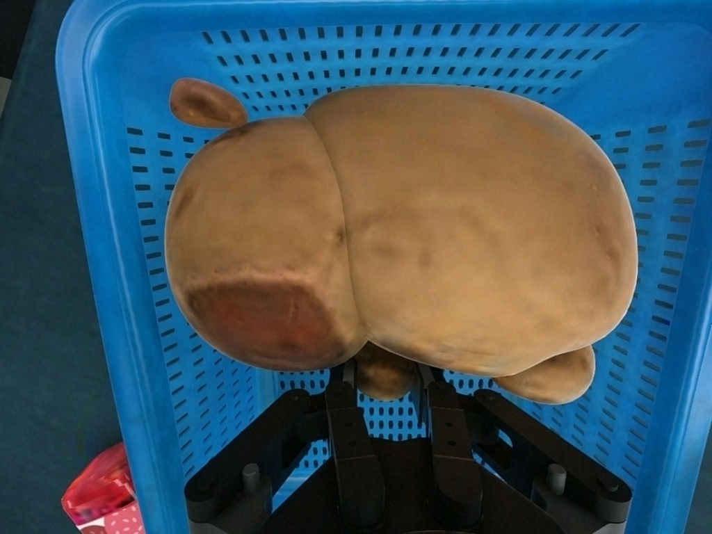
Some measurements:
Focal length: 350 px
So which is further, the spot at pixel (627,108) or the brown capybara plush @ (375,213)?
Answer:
the spot at pixel (627,108)
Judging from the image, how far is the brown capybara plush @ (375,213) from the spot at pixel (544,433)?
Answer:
9.9 centimetres
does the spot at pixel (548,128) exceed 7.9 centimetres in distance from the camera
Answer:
yes
